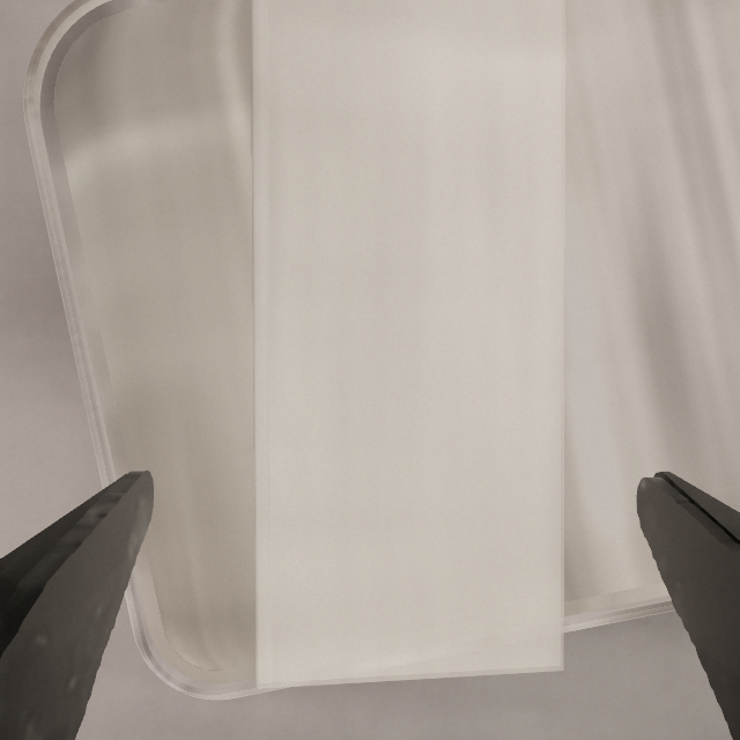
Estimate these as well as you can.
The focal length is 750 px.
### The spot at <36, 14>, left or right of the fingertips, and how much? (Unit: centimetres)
Around 10.2 cm to the left.

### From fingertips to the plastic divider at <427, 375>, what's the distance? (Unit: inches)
1.0 in.

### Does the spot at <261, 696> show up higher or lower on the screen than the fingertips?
The spot at <261, 696> is lower in the shot.

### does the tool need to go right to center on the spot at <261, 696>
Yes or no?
No

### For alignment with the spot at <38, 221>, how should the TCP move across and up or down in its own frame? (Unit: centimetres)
Shift 10.2 cm to the left and 1.3 cm up.

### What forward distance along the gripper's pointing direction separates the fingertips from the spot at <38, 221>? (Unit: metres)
Approx. 0.128 m.

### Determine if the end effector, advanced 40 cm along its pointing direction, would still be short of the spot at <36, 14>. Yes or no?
No

